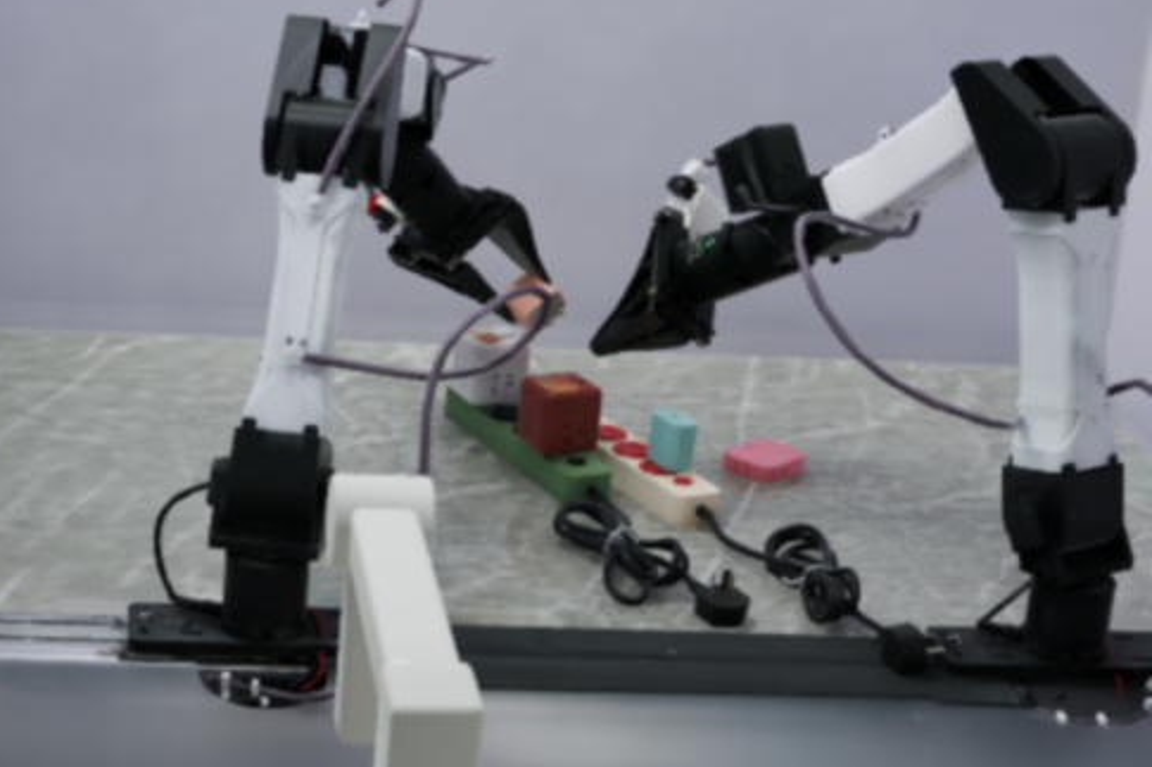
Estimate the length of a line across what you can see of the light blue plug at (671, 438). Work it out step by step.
Physical size ≈ 5.3 cm
Endpoints: (666, 469), (677, 410)
Size in the image = sqrt((677 - 666)^2 + (469 - 410)^2) = 60 px
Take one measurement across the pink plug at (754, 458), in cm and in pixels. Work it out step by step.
Physical size ≈ 7.2 cm
Endpoints: (724, 451), (802, 470)
Size in the image = sqrt((802 - 724)^2 + (470 - 451)^2) = 80 px
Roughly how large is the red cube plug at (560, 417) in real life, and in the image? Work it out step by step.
Physical size ≈ 7.5 cm
Endpoints: (560, 372), (560, 455)
Size in the image = 455 - 372 = 83 px
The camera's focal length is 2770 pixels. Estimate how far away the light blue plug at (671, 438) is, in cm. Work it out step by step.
Distance from the camera = focal length * physical size / size in the image = 2770 * 5.3 / 60 = 244.7 cm
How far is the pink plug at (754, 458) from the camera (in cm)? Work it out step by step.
Distance from the camera = focal length * physical size / size in the image = 2770 * 7.2 / 80 = 249.3 cm
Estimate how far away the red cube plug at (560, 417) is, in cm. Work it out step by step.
Distance from the camera = focal length * physical size / size in the image = 2770 * 7.5 / 83 = 250.3 cm
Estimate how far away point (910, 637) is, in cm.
207.2
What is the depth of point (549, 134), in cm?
275.2
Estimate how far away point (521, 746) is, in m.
1.922
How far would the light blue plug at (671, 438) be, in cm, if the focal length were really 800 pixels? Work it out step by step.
Distance from the camera = focal length * physical size / size in the image = 800 * 5.3 / 60 = 70.7 cm
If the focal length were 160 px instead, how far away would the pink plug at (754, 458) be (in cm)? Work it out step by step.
Distance from the camera = focal length * physical size / size in the image = 160 * 7.2 / 80 = 14.4 cm
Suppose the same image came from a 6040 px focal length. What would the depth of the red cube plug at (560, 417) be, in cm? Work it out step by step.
Distance from the camera = focal length * physical size / size in the image = 6040 * 7.5 / 83 = 545.8 cm
